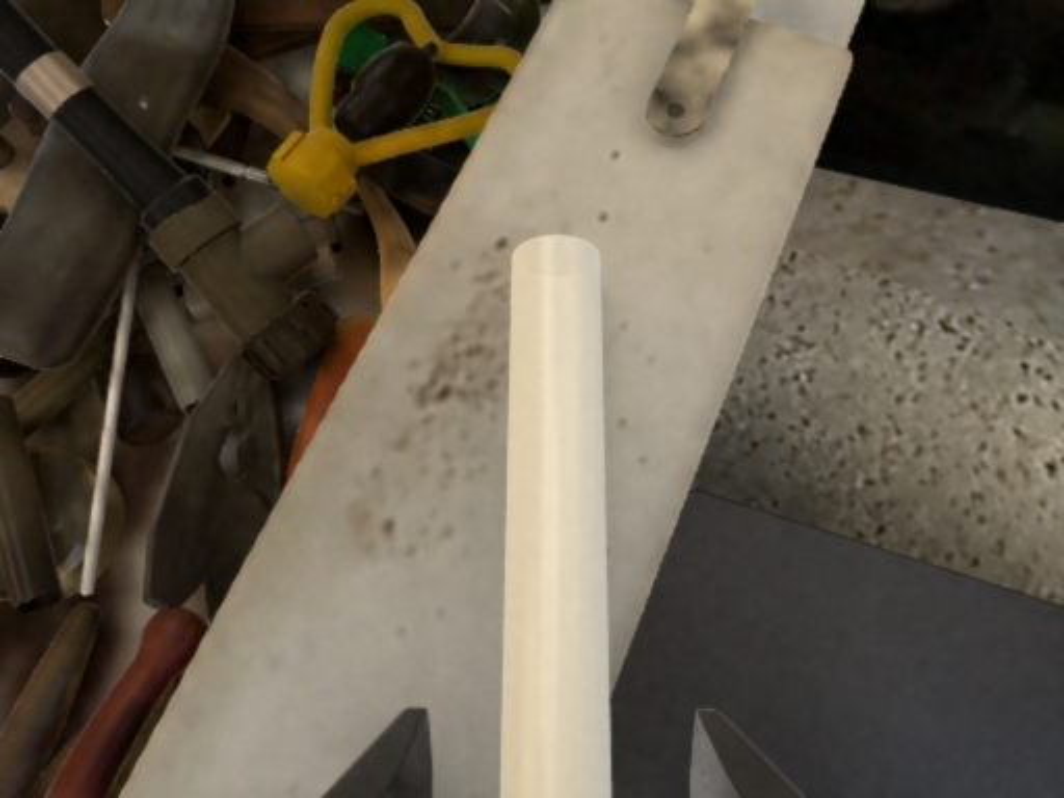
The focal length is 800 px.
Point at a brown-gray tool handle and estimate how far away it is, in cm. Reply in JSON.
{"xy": [42, 728], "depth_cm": 25.7}
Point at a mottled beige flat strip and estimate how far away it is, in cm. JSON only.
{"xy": [713, 52], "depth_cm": 17.2}
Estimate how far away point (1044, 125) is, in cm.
55.3
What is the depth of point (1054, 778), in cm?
50.2
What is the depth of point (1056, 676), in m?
0.522
